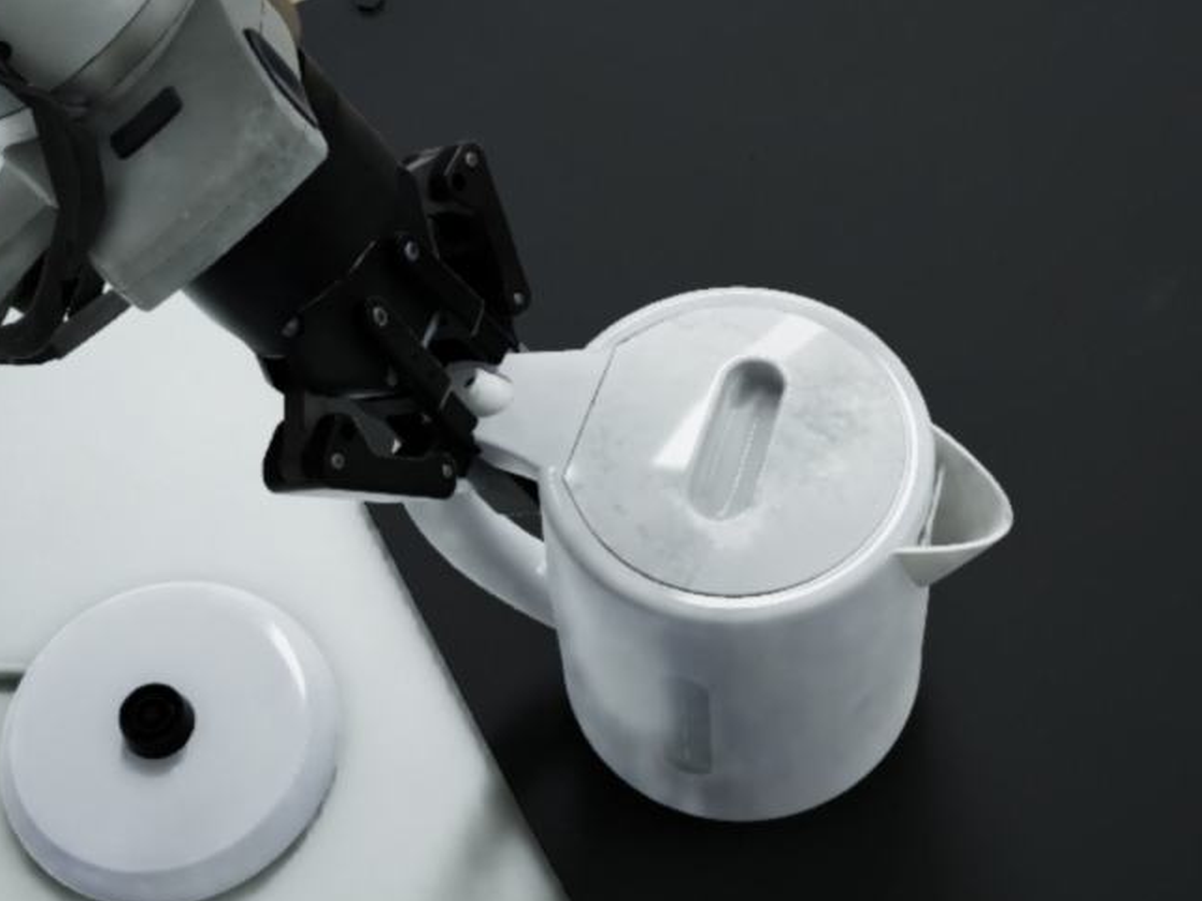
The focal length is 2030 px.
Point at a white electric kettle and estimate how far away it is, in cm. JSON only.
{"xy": [776, 546], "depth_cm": 60.1}
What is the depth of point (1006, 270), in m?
0.850
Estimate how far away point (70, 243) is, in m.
0.501
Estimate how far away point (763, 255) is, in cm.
87.1
